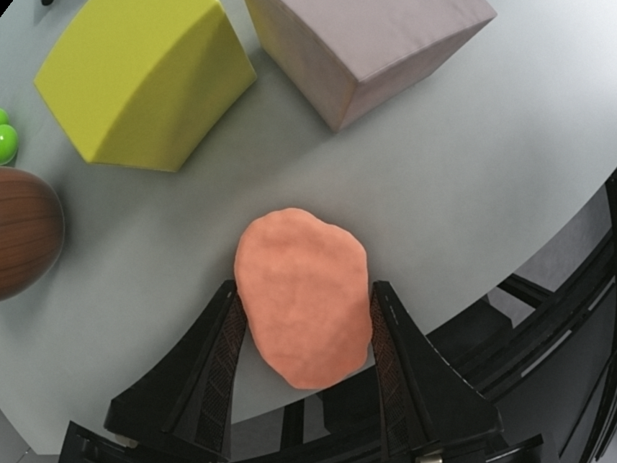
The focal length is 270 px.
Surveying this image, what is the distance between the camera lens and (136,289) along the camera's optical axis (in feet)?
0.416

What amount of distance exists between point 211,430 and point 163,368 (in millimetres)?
26

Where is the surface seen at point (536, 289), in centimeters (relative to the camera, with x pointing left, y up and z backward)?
(-40.0, -9.8, -34.3)

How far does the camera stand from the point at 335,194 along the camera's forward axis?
0.389 ft

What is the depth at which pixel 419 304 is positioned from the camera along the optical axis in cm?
12.5

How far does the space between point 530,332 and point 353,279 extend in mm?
214

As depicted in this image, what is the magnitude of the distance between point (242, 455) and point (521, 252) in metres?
1.580

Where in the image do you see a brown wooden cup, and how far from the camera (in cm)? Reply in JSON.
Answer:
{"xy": [32, 237], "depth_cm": 8.7}

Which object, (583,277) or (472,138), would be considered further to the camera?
(583,277)

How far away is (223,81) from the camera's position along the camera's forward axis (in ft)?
0.297

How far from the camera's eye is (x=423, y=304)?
126 millimetres

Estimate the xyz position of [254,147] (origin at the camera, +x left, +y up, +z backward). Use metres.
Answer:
(0.024, 0.038, -0.116)

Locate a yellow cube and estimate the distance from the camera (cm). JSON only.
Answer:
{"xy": [167, 55], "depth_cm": 5.6}

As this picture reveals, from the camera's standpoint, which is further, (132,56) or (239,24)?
(239,24)

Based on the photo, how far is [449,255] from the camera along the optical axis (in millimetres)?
122

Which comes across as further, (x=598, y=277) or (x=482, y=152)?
(x=598, y=277)

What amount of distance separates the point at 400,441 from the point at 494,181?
0.127 m

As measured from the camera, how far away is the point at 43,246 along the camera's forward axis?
0.316ft

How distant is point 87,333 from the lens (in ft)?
0.437
